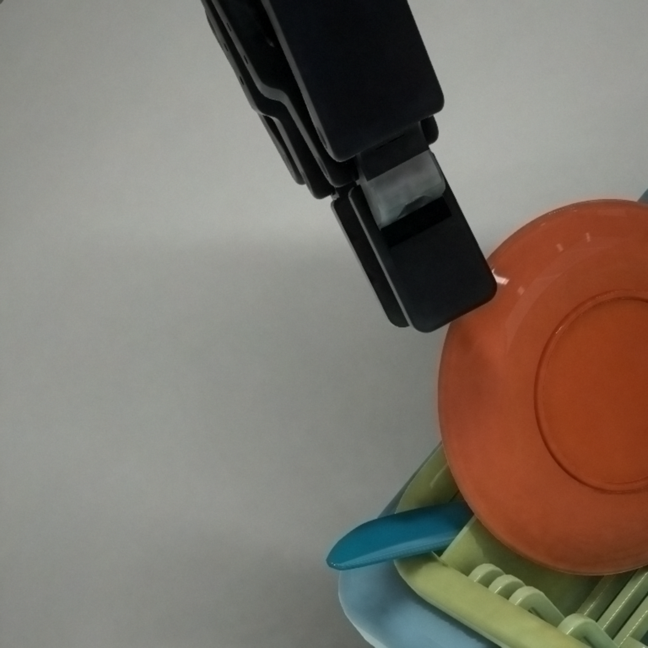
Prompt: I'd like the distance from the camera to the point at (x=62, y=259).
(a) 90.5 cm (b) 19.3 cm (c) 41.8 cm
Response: a

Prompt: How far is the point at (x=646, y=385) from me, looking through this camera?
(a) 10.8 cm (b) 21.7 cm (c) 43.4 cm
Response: c

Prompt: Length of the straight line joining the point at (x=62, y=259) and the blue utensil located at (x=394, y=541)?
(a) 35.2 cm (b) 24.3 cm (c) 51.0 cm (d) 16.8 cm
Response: c

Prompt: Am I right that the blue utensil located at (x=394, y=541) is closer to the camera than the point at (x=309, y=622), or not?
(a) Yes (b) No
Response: a

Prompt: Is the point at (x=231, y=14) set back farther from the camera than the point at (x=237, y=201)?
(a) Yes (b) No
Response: b

